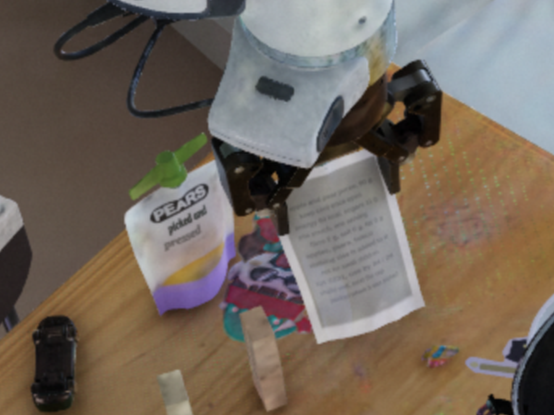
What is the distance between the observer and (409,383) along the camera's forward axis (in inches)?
58.26

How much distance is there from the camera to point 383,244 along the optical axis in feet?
4.839

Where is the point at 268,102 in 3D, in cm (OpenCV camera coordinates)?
(-0.4, -5.8, 127.0)

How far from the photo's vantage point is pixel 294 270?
1470mm

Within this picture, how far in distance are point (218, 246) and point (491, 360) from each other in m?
0.196

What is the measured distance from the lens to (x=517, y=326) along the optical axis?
1.498 meters

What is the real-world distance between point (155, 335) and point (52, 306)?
7.8cm

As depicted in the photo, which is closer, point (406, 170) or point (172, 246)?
point (172, 246)

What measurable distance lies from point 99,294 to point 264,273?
113mm

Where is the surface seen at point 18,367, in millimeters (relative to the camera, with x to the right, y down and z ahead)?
(-172, 106, 1526)

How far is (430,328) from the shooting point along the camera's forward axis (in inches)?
59.28

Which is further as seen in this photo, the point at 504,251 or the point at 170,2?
the point at 504,251

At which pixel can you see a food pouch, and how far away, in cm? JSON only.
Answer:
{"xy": [167, 254], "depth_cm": 149.8}

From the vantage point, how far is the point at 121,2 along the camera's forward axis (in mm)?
1253

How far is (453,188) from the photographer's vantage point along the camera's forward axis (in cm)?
158.0

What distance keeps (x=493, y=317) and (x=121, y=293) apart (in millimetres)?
253

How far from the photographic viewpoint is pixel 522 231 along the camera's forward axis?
5.079 ft
